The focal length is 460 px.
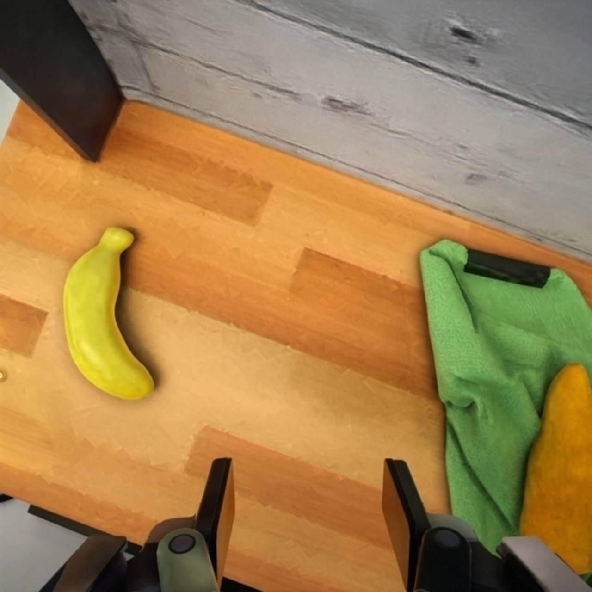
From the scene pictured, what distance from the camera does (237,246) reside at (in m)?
0.28

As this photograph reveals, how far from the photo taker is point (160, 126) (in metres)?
0.28

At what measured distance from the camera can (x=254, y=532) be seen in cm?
26.6

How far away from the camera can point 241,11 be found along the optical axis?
0.559ft

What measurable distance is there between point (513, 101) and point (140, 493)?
270mm

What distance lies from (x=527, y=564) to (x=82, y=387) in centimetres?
24.3

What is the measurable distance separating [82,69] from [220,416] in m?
0.20

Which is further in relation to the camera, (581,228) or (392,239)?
(392,239)

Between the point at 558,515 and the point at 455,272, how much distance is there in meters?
0.13

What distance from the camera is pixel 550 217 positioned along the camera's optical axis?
0.24 metres

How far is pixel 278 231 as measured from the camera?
0.28 meters

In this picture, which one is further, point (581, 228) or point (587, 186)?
point (581, 228)

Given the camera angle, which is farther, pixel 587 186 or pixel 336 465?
pixel 336 465

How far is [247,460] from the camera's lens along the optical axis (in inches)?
10.59

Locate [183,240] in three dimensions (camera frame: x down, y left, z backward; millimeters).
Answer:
(-33, 67, -276)

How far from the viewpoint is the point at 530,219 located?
252 millimetres

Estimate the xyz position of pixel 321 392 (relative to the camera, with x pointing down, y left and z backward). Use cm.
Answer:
(5.7, -1.5, -27.2)
